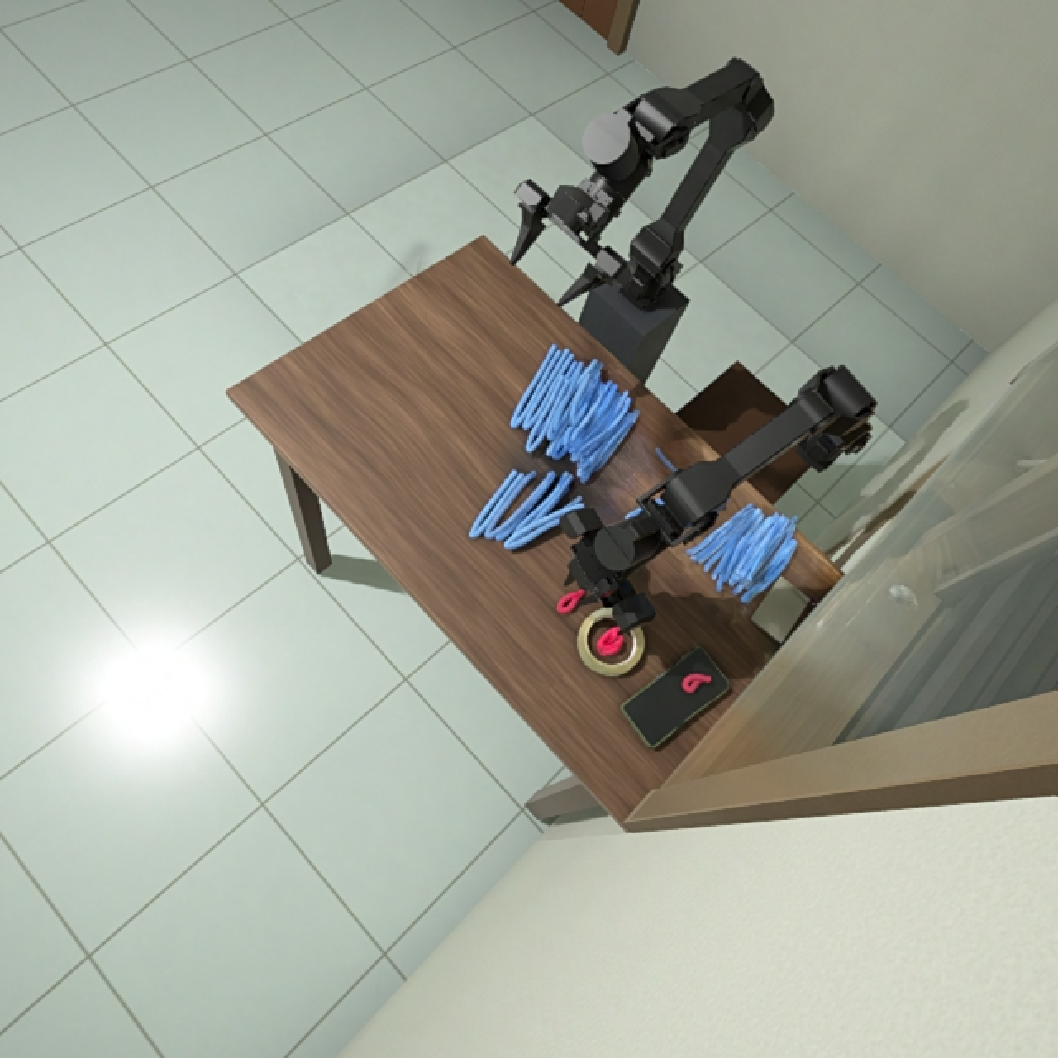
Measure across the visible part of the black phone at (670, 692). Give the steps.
Real span ≈ 7.4 cm
Edges: (658, 676), (690, 717)
Span in the image = √((690 - 658)² + (717 - 676)²) = 52 px
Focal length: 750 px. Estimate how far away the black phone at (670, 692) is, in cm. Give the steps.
Depth = focal length · real span / span in the image = 750 · 7.4 / 52 = 106.7 cm
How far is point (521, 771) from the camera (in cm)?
176.1
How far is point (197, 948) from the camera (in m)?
1.518
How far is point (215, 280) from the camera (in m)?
2.158
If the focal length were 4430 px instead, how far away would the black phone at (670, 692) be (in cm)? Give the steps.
Depth = focal length · real span / span in the image = 4430 · 7.4 / 52 = 630.4 cm
